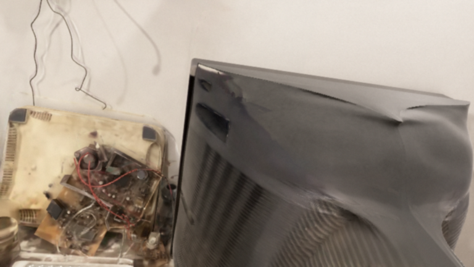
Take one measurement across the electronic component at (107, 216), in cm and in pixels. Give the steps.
Physical size ≈ 25.7 cm
Endpoints: (90, 253), (136, 160)
Size in pixels = √((136 - 90)² + (253 - 160)²) = 104 px
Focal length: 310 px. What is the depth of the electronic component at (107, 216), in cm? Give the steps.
Depth = focal length · physical size / size in pixels = 310 · 25.7 / 104 = 76.6 cm
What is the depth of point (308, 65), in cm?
80.7
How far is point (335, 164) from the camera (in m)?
0.47
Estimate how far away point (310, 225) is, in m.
0.47
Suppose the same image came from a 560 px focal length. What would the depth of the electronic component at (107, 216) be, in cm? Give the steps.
Depth = focal length · physical size / size in pixels = 560 · 25.7 / 104 = 138.4 cm
